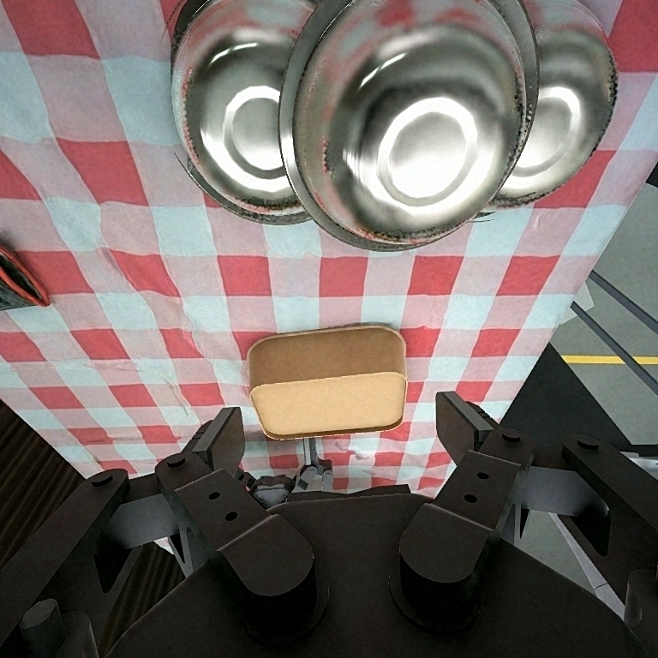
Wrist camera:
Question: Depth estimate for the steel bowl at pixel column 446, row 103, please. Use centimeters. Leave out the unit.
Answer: 12.9

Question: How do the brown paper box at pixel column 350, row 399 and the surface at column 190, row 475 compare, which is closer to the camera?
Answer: surface at column 190, row 475

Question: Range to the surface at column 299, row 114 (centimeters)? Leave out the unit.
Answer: 15.9

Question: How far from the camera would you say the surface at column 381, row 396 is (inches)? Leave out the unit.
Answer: 12.4

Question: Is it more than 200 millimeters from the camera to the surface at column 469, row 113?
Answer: no

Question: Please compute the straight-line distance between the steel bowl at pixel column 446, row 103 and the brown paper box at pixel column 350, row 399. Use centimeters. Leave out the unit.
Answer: 24.6

